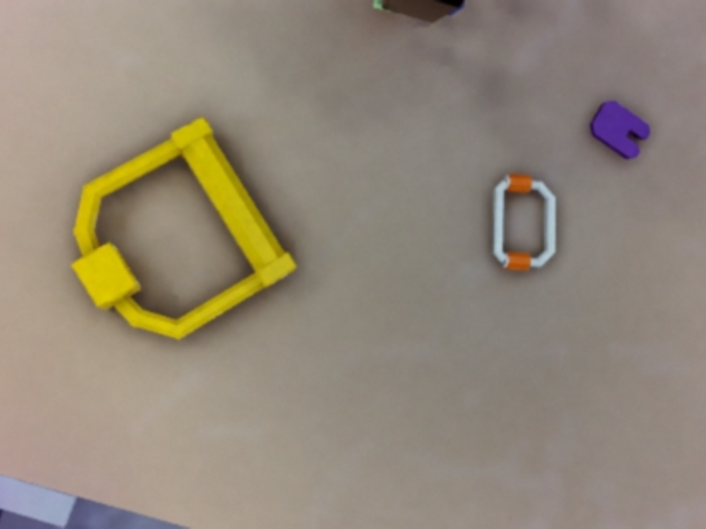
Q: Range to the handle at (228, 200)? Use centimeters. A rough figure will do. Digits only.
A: 37
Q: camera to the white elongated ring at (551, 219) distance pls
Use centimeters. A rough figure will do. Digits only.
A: 41
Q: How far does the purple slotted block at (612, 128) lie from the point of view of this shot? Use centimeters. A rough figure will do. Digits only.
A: 43
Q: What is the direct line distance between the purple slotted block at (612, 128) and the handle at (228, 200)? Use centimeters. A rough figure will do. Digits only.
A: 24
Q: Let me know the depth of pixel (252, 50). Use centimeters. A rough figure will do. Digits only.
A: 40
